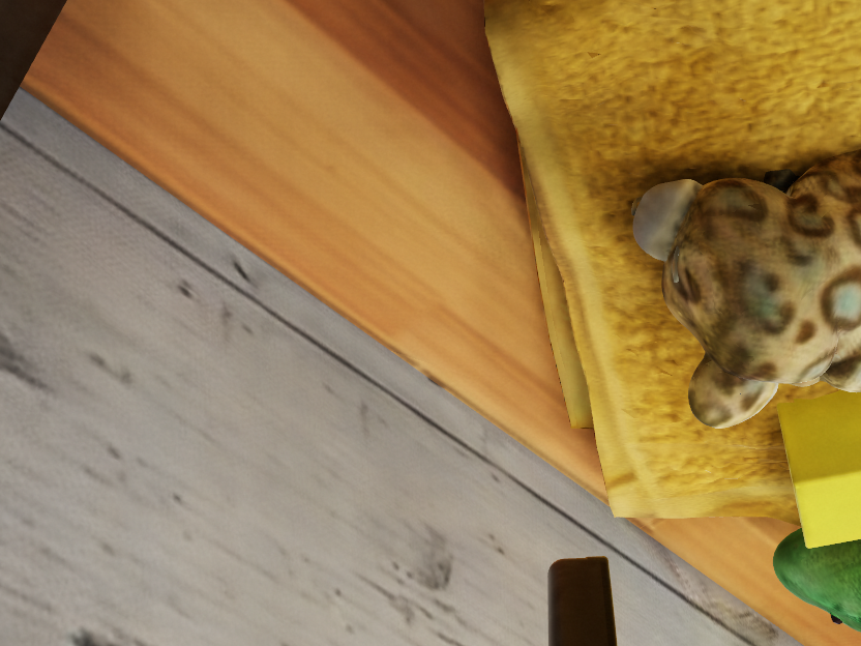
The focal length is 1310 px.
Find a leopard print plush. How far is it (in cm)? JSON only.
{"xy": [784, 272], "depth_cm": 22.6}
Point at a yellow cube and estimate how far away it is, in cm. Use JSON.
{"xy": [828, 444], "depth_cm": 26.9}
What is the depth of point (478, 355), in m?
0.305
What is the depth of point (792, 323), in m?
0.227
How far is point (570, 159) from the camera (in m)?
0.247
